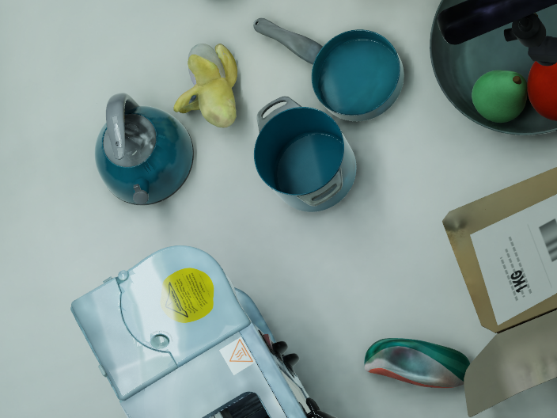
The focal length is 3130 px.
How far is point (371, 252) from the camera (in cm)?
378.9
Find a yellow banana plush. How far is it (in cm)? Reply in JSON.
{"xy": [210, 86], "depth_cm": 387.6}
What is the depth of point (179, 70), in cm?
395.1
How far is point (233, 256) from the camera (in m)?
3.841
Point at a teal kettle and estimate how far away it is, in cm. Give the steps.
Position in the image: (148, 186)
Endpoints: (98, 134), (188, 176)
Apparent size = √((188 − 98)² + (176 − 134)²) = 99 px
Actual size ≈ 12.4 cm
Distance from the camera = focal length × actual size / apparent size = 3130 × 12.4 / 99 = 392.0 cm
